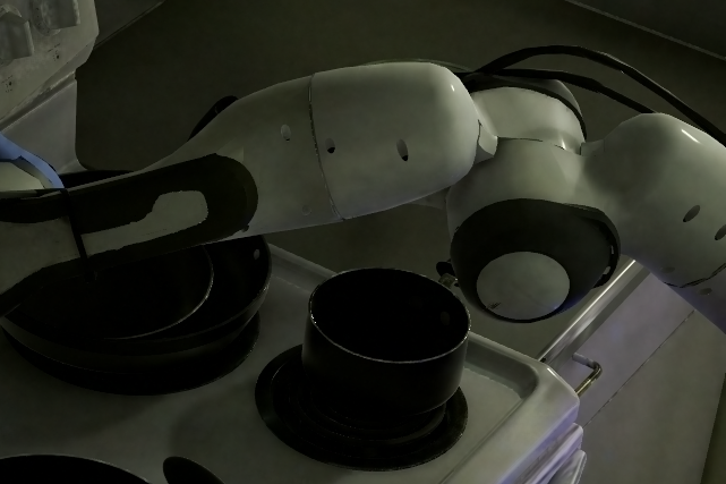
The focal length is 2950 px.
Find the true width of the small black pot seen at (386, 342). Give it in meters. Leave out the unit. 0.15
